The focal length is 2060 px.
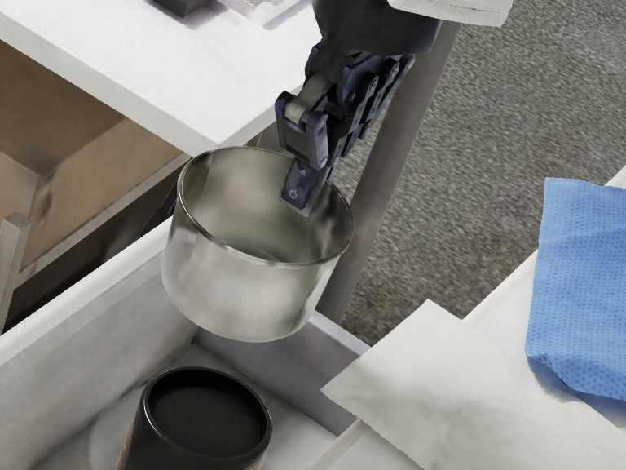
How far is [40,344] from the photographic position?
4.091ft

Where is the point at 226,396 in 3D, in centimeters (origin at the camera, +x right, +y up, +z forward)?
(-5.6, -10.5, 133.6)

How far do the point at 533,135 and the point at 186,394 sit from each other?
187.6 cm

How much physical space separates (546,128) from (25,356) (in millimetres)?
2011

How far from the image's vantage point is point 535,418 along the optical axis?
4.011ft

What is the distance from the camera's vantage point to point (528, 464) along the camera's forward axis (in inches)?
46.71

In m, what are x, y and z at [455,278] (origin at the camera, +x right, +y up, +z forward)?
(0.194, -0.060, 2.807)

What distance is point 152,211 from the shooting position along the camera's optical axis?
2.16 metres

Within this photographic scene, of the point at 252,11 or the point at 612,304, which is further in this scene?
the point at 252,11

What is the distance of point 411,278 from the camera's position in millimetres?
2779

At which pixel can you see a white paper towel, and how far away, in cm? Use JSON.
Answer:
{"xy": [432, 396], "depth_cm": 121.0}

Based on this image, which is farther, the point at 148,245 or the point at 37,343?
the point at 148,245

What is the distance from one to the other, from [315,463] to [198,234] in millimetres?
144

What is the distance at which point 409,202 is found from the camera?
291.1cm

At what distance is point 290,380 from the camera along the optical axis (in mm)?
1469

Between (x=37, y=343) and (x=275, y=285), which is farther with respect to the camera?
(x=37, y=343)

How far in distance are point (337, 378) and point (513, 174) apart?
73.93 inches

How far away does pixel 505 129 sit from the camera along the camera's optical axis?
123.14 inches
